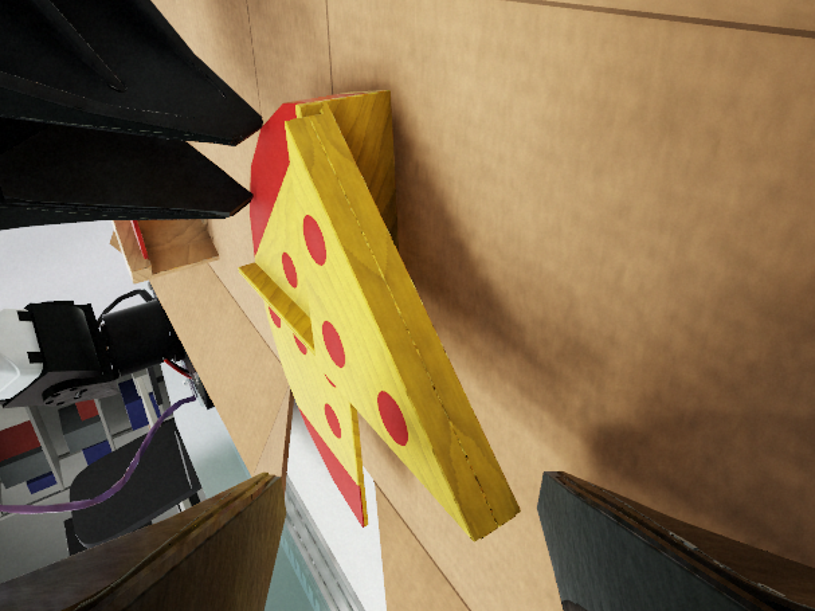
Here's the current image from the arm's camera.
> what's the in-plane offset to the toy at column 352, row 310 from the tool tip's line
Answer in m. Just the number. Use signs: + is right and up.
-0.012, +0.016
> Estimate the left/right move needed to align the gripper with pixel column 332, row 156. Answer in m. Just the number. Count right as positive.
-0.016
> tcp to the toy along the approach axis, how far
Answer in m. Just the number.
0.026
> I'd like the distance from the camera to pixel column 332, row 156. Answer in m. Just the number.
0.128
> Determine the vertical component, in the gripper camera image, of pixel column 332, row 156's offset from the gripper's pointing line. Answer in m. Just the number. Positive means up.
+0.043
